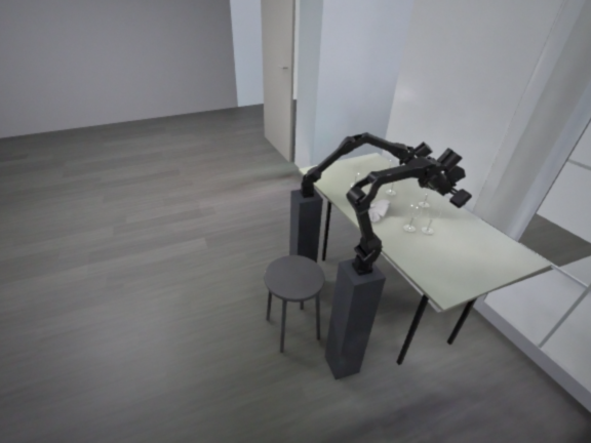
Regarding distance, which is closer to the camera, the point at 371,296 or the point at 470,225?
the point at 371,296

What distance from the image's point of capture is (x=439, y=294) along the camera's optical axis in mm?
1271

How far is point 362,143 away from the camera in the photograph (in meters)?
1.584

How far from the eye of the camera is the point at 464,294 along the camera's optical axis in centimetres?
127.6

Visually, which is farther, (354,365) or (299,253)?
(299,253)

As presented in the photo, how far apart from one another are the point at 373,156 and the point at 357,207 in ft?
4.114

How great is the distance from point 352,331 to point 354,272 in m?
0.326

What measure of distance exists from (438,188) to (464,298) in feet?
1.405

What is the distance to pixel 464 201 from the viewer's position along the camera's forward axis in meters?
1.181

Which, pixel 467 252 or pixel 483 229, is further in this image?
pixel 483 229

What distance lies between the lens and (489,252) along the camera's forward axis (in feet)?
4.847

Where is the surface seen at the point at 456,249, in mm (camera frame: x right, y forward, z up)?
(705, 1486, -125)

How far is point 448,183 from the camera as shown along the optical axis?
1.206 m

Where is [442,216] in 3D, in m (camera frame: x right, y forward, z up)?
(0.737, 1.688, 0.023)

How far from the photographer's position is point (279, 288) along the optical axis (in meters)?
1.613

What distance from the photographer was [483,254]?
1.465 m

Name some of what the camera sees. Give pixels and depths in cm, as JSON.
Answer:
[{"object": "stool", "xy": [304, 271], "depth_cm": 171.8}]

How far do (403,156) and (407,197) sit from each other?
31.8 centimetres
